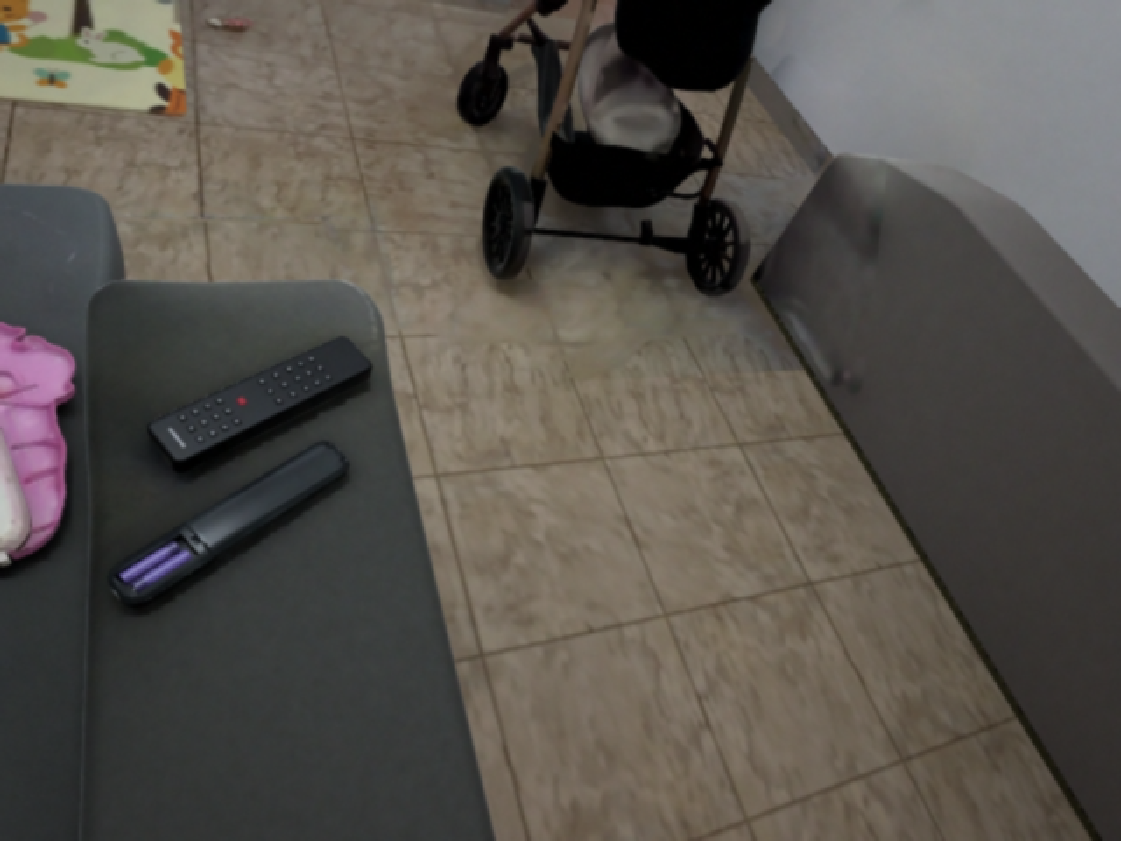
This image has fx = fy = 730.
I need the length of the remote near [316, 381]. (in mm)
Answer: 201
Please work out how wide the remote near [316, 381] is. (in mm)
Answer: 52
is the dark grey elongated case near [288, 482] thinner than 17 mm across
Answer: no
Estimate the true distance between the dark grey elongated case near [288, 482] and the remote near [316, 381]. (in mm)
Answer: 108
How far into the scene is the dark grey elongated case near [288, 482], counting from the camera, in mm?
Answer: 619
